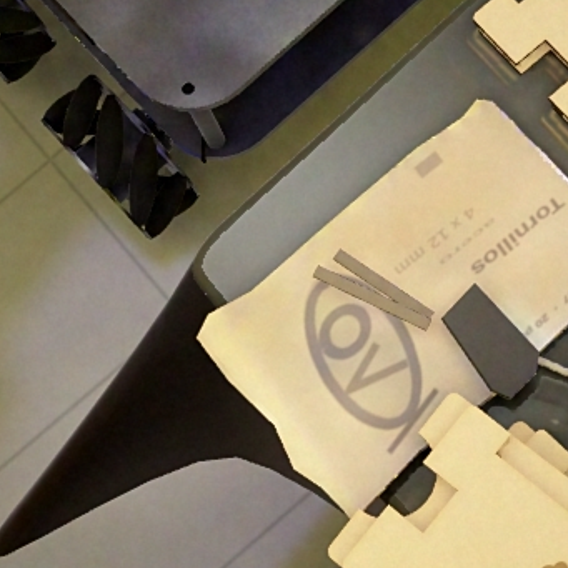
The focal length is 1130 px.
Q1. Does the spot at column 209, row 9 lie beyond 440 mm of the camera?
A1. yes

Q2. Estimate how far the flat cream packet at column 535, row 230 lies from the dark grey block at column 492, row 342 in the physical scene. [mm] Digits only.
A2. 58

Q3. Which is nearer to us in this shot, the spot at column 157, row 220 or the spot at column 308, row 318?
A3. spot at column 308, row 318

